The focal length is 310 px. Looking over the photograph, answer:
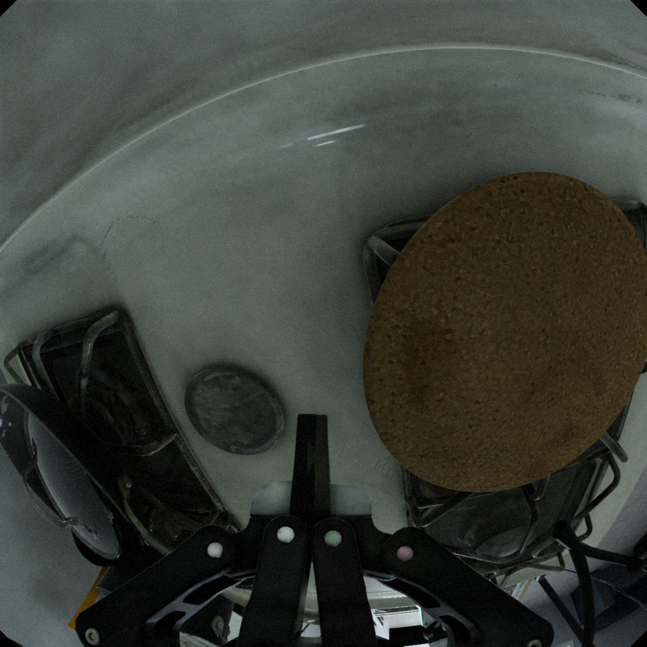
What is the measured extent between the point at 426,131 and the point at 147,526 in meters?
0.344

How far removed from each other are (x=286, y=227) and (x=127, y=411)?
231 mm

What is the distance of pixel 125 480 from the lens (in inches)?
6.89

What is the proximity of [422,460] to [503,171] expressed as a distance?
0.545ft

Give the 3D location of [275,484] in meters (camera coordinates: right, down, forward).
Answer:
(-0.014, 0.048, 0.082)

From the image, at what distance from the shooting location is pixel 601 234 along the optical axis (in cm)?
9.7

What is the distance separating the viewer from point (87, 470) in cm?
14.9

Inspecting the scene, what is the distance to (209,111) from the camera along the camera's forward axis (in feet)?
0.314

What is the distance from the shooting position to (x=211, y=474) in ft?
0.795

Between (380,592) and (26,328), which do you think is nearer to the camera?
(26,328)

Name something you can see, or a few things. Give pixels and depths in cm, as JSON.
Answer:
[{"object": "grate", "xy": [94, 329], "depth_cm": 16.7}, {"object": "drip pan", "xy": [146, 471], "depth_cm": 28.4}, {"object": "frying pan", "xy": [112, 475], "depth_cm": 17.0}, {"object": "cork mat", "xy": [543, 260], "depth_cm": 10.6}]

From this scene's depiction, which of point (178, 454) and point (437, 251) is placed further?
point (178, 454)

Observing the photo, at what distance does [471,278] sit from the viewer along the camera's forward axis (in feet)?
0.373

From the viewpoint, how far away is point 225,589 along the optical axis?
0.067 meters

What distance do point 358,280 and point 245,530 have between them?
0.444 feet

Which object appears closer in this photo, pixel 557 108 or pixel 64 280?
pixel 557 108

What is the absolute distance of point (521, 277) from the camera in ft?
0.362

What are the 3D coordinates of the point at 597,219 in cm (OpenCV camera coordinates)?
(12.5, -4.8, 9.5)
